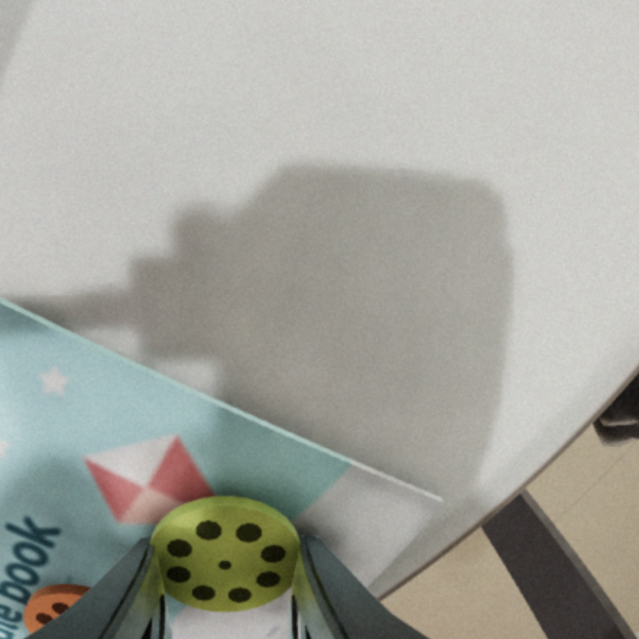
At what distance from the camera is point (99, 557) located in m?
0.086

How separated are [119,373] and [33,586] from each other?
6.2 centimetres

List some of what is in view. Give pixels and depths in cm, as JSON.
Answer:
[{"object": "green stencil disc", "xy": [195, 561], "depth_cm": 8.4}]

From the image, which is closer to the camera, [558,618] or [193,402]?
[193,402]

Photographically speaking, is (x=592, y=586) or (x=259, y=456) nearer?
(x=259, y=456)

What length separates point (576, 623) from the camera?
0.241 metres

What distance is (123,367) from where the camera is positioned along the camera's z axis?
0.075 m

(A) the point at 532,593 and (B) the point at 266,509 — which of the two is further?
(A) the point at 532,593

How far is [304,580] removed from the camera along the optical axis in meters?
0.074

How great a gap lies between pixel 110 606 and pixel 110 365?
0.039m

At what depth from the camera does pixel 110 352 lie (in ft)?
0.247

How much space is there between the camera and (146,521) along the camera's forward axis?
0.085m

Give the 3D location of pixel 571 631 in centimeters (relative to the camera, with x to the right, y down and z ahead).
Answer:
(17.0, 18.8, 23.9)

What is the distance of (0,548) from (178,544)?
4.3cm

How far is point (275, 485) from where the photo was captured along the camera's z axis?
8.7 centimetres

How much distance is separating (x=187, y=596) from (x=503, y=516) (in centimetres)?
32.9

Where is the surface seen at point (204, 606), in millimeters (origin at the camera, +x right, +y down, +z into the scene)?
(-22, 60, 88)

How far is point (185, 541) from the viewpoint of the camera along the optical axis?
82 millimetres
